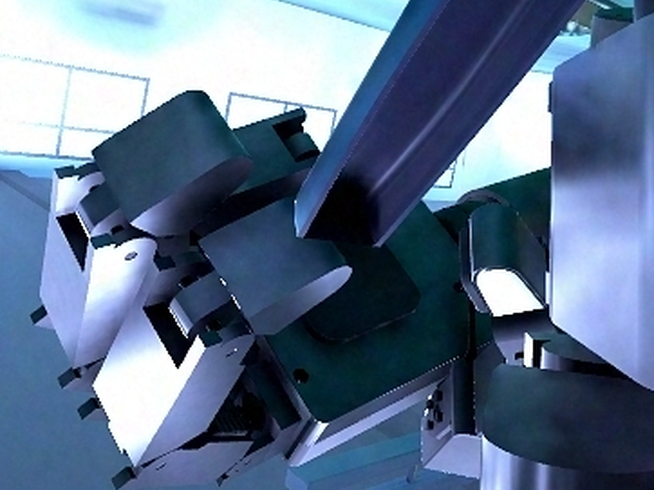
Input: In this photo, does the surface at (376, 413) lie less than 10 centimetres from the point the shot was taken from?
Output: no
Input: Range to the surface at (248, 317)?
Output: around 16.7 centimetres
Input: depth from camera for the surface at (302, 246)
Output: around 17.6 centimetres
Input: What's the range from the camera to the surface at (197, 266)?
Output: around 18.0 centimetres
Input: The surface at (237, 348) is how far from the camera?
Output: around 17.4 centimetres
